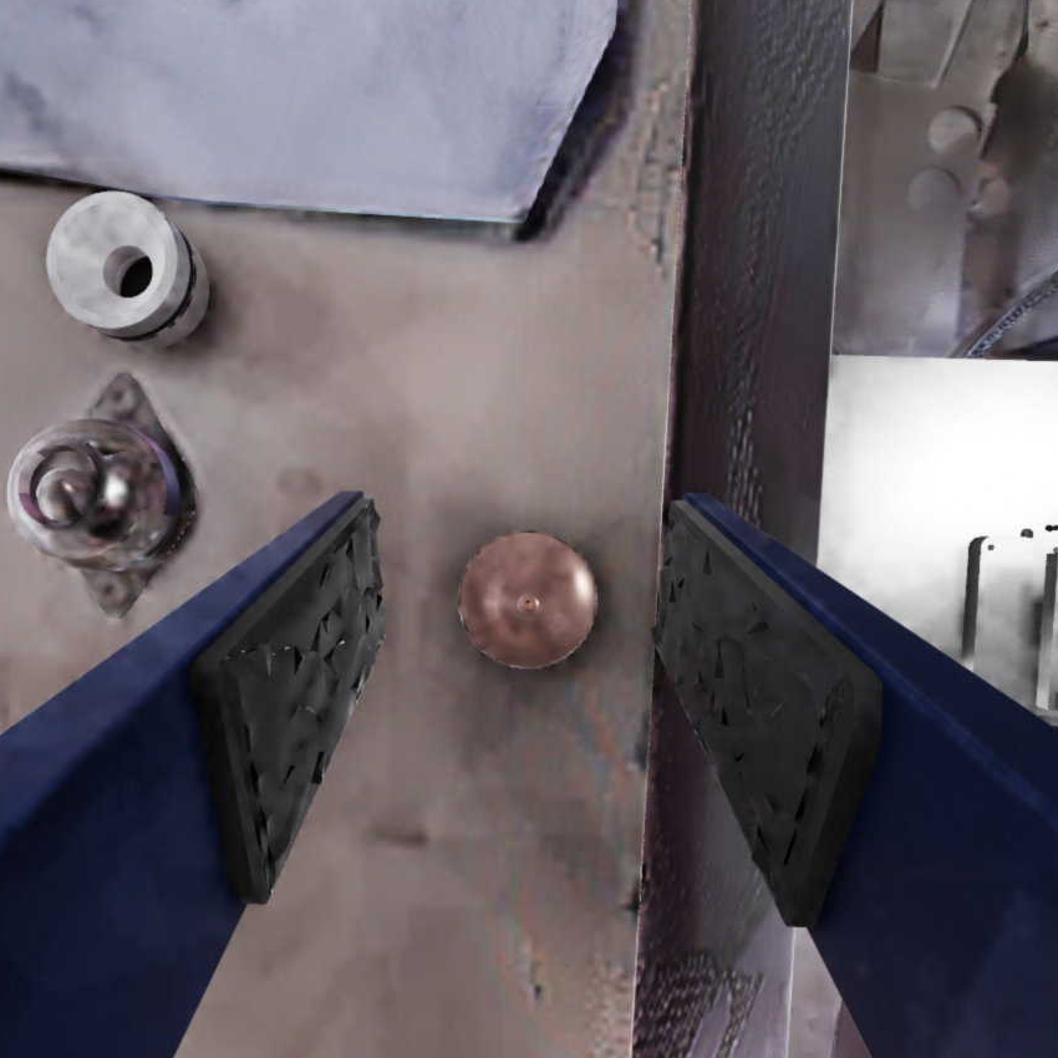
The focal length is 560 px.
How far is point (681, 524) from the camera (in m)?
0.079
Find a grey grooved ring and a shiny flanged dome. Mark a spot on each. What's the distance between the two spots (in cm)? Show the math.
Grey grooved ring: pixel (108, 218), depth ≈ 10.3 cm
Shiny flanged dome: pixel (125, 524), depth ≈ 10.5 cm
Offset across the image ≈ 5.6 cm
Depth offset = 10.5 - 10.3 = 0.2 cm
Distance = √(offset across the image² + depth offset²) = √(5.6² + 0.2²) = 5.6 cm
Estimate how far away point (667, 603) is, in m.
0.086
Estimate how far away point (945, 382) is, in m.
0.549
